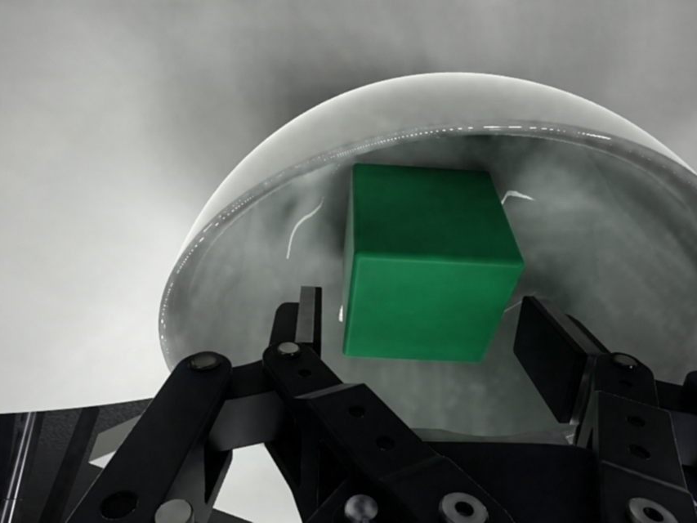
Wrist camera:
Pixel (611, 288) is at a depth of 17.1cm.
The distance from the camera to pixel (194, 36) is 15.3cm.
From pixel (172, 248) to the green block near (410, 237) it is 12.1cm.
